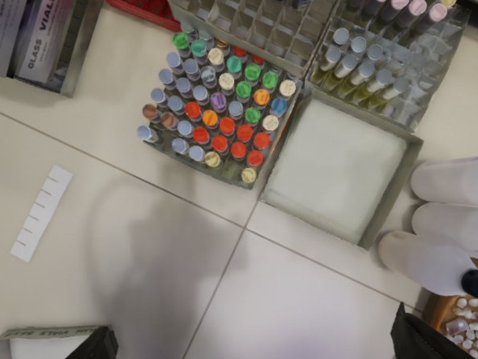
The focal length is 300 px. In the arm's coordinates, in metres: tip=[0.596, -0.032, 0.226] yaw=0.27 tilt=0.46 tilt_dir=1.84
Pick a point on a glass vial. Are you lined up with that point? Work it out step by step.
Glass vial: at (317, 78)
Spot straight below the gripper: (244, 217)
Error right in the picture ≈ 0.095 m
Error up in the picture ≈ 0.170 m
Picture right, in the arm's axes = (cos(yaw), sin(yaw)) = (cos(0.27), sin(0.27)) = (0.964, 0.267)
Picture up, in the arm's axes = (-sin(yaw), cos(yaw)) = (-0.267, 0.964)
Move = error right × picture right + error up × picture up = 0.095 × (0.964, 0.267) + 0.170 × (-0.267, 0.964) = (0.046, 0.189) m
Target = tip + move = (0.596, -0.032) + (0.046, 0.189) = (0.642, 0.157) m
Length of the move = √(0.046² + 0.189²) = 0.195 m
Lined up (within 0.02 m)? 0.195 ≥ 0.02, so no
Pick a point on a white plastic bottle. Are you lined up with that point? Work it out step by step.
White plastic bottle: at (444, 275)
Spot straight below the gripper: (244, 217)
Error right in the picture ≈ 0.185 m
Error up in the picture ≈ -0.047 m
Picture right, in the arm's axes = (cos(yaw), sin(yaw)) = (cos(0.27), sin(0.27)) = (0.964, 0.267)
Picture up, in the arm's axes = (-sin(yaw), cos(yaw)) = (-0.267, 0.964)
Move = error right × picture right + error up × picture up = 0.185 × (0.964, 0.267) + (-0.047) × (-0.267, 0.964) = (0.191, 0.004) m
Target = tip + move = (0.596, -0.032) + (0.191, 0.004) = (0.787, -0.028) m
Length of the move = √(0.191² + 0.004²) = 0.191 m
Lined up (within 0.02 m)? 0.191 ≥ 0.02, so no
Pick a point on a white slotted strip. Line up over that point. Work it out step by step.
White slotted strip: at (49, 209)
Spot straight below the gripper: (244, 217)
Error right in the picture ≈ -0.264 m
Error up in the picture ≈ 0.020 m
Picture right, in the arm's axes = (cos(yaw), sin(yaw)) = (cos(0.27), sin(0.27)) = (0.964, 0.267)
Picture up, in the arm's axes = (-sin(yaw), cos(yaw)) = (-0.267, 0.964)
Move = error right × picture right + error up × picture up = -0.264 × (0.964, 0.267) + 0.020 × (-0.267, 0.964) = (-0.260, -0.051) m
Target = tip + move = (0.596, -0.032) + (-0.260, -0.051) = (0.336, -0.083) m
Length of the move = √((-0.260)² + (-0.051)²) = 0.265 m
Lined up before moving (within 0.02 m)? 0.265 ≥ 0.02, so no
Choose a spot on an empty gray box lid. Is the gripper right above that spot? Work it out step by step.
Empty gray box lid: at (344, 181)
Spot straight below the gripper: (244, 217)
Error right in the picture ≈ 0.133 m
Error up in the picture ≈ 0.043 m
Picture right, in the arm's axes = (cos(yaw), sin(yaw)) = (cos(0.27), sin(0.27)) = (0.964, 0.267)
Picture up, in the arm's axes = (-sin(yaw), cos(yaw)) = (-0.267, 0.964)
Move = error right × picture right + error up × picture up = 0.133 × (0.964, 0.267) + 0.043 × (-0.267, 0.964) = (0.117, 0.077) m
Target = tip + move = (0.596, -0.032) + (0.117, 0.077) = (0.713, 0.045) m
Length of the move = √(0.117² + 0.077²) = 0.140 m
Lined up (within 0.02 m)? 0.140 ≥ 0.02, so no
